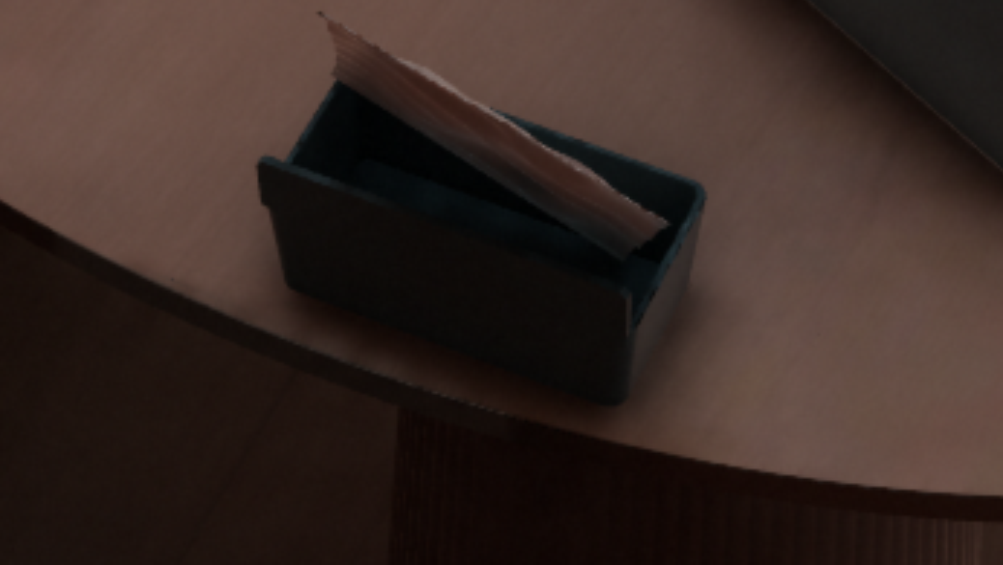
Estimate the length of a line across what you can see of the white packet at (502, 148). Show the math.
True size ≈ 9.7 cm
Endpoints: (333, 41), (646, 240)
Size in the image = √((646 - 333)² + (240 - 41)²) = 371 px
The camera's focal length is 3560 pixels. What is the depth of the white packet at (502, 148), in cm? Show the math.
Distance = focal length · true size / size in the image = 3560 · 9.7 / 371 = 93.1 cm
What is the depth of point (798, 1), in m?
1.04
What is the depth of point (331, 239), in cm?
95.2
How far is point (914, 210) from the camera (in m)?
1.00
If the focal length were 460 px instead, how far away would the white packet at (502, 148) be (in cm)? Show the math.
Distance = focal length · true size / size in the image = 460 · 9.7 / 371 = 12.0 cm
